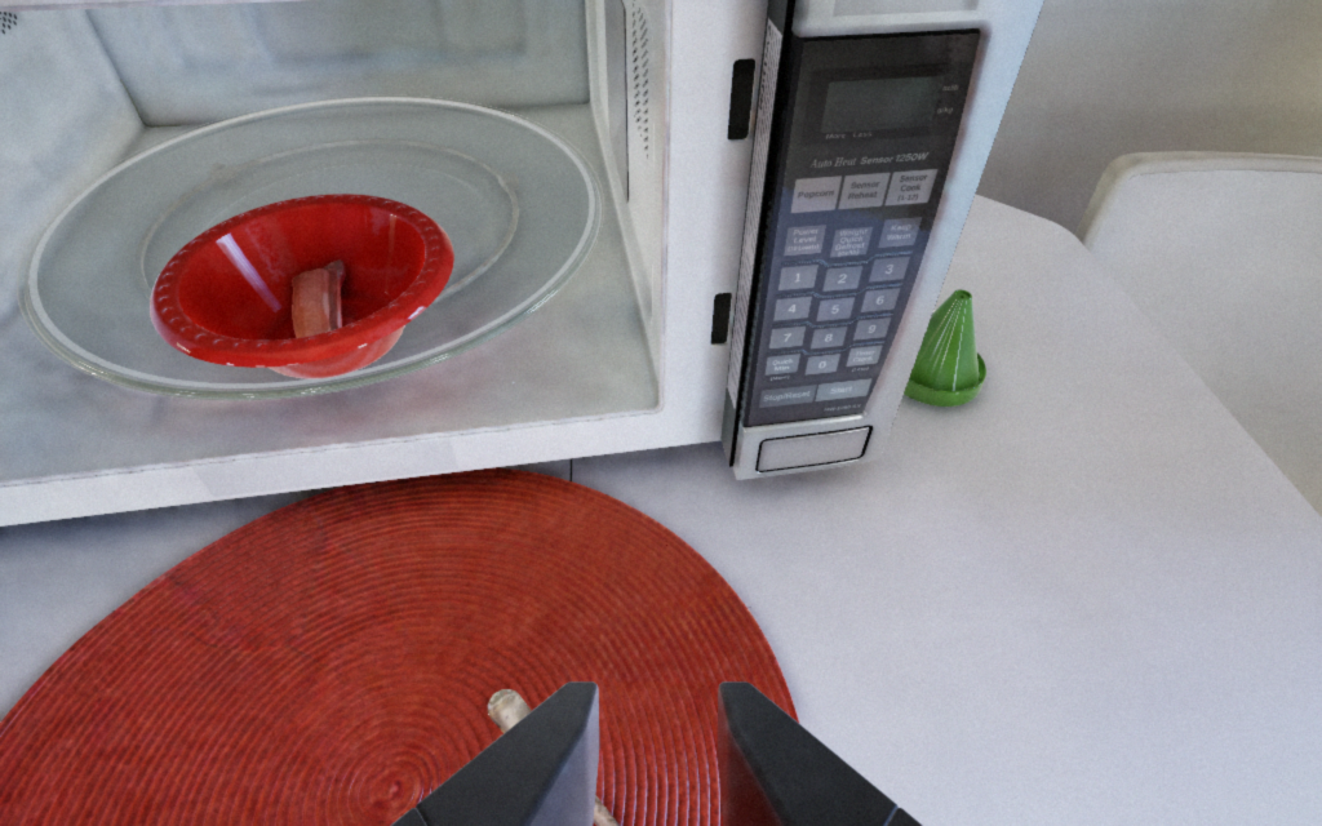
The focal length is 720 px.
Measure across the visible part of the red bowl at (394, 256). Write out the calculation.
Actual span: about 14.3 cm
Edge pixels: (153, 286), (443, 286)
Span in the image = 443 - 153 = 290 px
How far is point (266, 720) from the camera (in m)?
0.334
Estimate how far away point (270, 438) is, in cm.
38.7
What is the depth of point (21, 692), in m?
0.344
